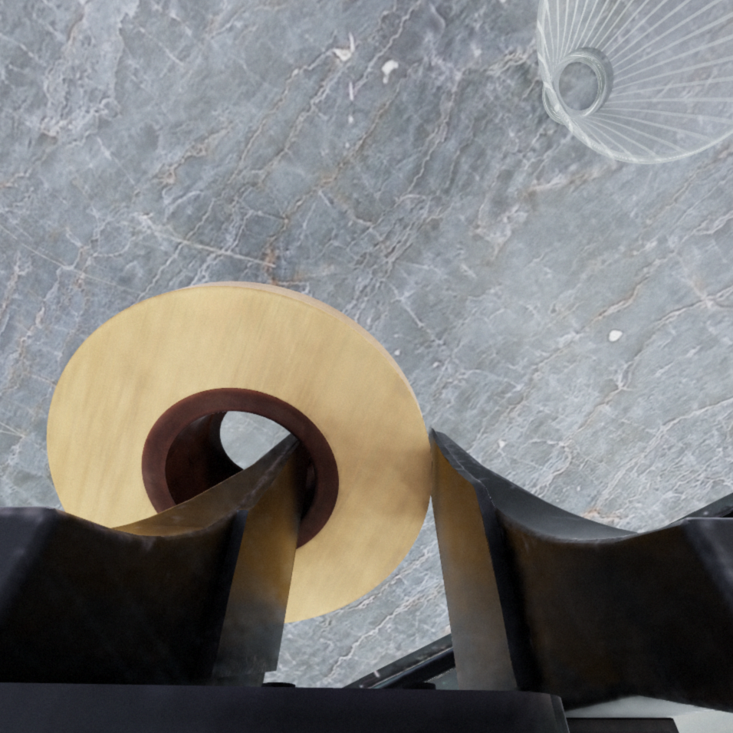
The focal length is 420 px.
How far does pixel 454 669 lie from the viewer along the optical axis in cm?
34.3

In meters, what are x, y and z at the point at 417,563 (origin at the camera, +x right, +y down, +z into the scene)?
(0.039, 0.150, 0.316)

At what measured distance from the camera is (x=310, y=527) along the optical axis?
136mm

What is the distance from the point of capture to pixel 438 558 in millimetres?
315

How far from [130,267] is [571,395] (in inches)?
11.43

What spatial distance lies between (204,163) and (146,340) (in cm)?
16.6

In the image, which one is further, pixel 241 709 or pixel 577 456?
pixel 577 456

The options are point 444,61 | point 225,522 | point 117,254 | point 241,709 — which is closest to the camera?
point 241,709

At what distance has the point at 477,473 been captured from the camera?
0.334 ft

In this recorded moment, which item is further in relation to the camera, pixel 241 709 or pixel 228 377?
pixel 228 377

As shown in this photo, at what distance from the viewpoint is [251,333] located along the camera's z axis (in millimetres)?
117

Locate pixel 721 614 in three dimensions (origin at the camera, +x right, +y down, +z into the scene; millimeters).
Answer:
(26, 18, 30)

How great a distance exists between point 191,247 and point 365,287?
4.22 inches

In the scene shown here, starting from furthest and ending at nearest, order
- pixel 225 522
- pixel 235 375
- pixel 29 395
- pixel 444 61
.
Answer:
pixel 29 395
pixel 444 61
pixel 235 375
pixel 225 522

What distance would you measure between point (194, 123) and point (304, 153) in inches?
2.44

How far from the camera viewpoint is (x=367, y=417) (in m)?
0.12

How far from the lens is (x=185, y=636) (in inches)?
2.35

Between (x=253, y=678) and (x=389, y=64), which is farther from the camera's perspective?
(x=389, y=64)

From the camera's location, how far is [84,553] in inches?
1.51

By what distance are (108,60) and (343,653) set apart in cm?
43.3

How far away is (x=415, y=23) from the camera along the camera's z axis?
221 millimetres

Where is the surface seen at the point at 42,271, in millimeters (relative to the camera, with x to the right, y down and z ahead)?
(-199, -58, 258)

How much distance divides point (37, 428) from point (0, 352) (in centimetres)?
5.5
